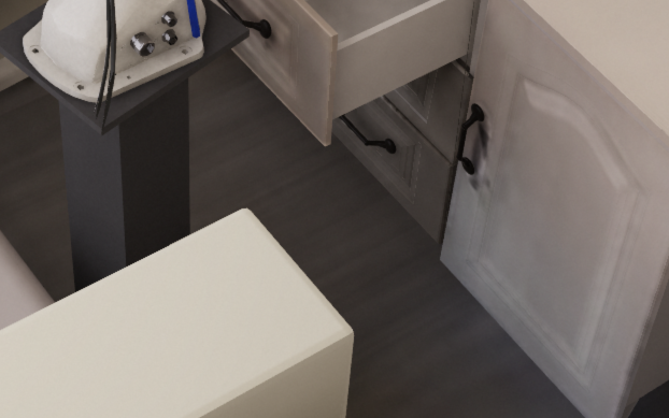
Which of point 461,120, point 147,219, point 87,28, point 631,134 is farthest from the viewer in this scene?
point 461,120

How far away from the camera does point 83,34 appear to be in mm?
2175

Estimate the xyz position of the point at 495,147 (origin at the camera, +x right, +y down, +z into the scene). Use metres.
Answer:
(0.222, -0.085, 2.606)

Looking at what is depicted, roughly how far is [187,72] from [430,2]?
37.3cm

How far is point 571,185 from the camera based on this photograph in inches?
97.59

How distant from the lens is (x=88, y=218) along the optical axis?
2.495m

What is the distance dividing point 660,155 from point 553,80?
7.92 inches

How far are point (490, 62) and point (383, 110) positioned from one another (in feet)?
1.122

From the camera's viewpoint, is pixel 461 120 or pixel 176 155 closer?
pixel 176 155

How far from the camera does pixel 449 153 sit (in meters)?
2.714

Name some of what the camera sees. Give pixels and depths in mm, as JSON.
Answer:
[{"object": "drawer", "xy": [363, 131], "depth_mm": 2910}]

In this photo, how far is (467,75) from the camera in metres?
2.578

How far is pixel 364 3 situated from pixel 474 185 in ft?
1.013

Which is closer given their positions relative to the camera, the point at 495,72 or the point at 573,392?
the point at 495,72

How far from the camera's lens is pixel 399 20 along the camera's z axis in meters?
2.414

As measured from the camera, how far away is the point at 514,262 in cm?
269.4

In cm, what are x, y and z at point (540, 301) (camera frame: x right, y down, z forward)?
(29.2, 13.1, 267.9)

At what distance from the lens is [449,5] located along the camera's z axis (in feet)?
8.064
